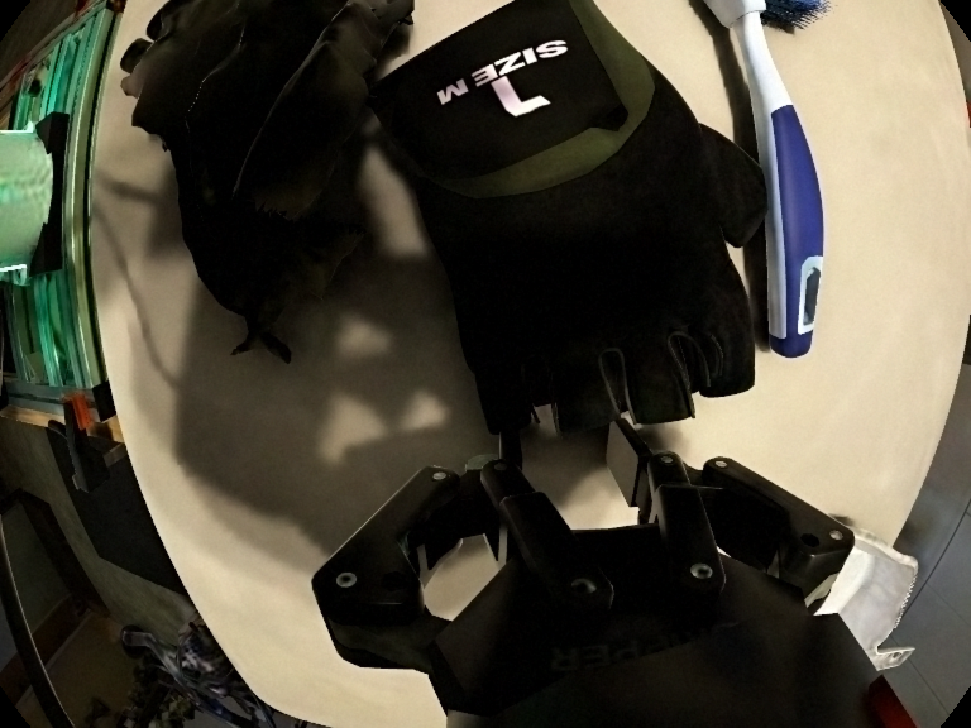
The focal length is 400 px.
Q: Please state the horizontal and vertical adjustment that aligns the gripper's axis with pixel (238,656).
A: You'd go 25.1 centimeters to the left and 23.8 centimeters down.
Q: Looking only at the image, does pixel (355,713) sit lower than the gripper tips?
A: Yes.
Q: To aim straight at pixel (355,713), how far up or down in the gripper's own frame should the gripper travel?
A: Nudge it 30.2 centimeters down.
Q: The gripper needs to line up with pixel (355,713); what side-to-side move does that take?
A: 15.1 centimeters to the left, roughly.
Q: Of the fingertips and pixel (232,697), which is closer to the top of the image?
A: The fingertips are nearer the top of the image than pixel (232,697).
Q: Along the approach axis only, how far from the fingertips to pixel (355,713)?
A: Roughly 0.6 centimeters.
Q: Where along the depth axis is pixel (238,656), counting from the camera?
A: Looks like 24.0 centimeters.
